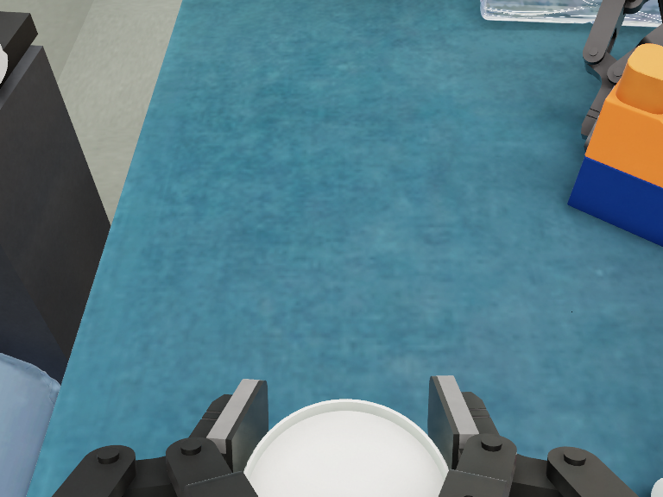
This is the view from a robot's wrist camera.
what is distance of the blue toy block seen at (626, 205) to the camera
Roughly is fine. About 38 cm
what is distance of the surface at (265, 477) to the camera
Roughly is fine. About 18 cm
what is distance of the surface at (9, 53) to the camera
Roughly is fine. About 49 cm
